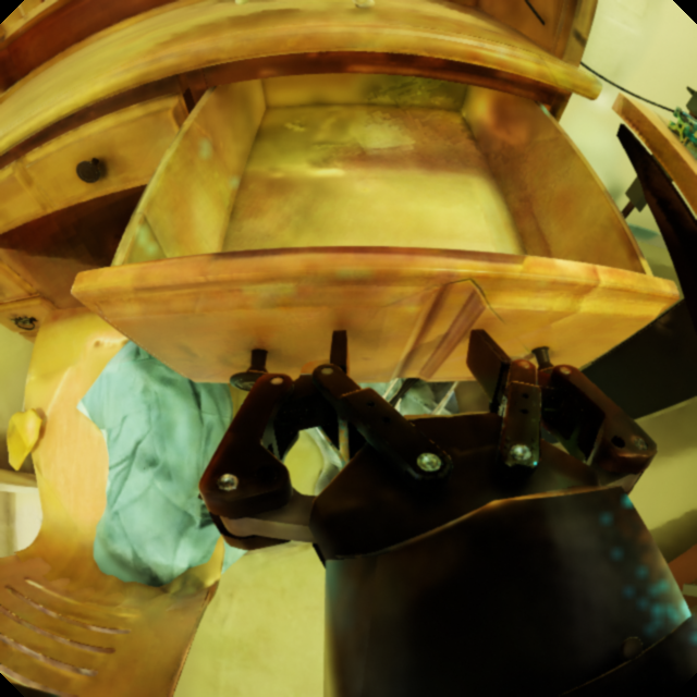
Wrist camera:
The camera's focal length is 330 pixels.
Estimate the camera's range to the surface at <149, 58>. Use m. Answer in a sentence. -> The distance between the lens and the surface at <149, 58> is 0.16 m.
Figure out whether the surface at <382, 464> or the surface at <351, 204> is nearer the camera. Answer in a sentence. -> The nearer to the camera, of the surface at <351, 204> and the surface at <382, 464>, is the surface at <382, 464>.
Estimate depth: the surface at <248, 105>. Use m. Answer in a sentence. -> Seen from the camera, the surface at <248, 105> lies at a depth of 0.32 m.
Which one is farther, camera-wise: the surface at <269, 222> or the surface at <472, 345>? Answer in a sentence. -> For the surface at <269, 222> versus the surface at <472, 345>, the deeper object is the surface at <269, 222>.
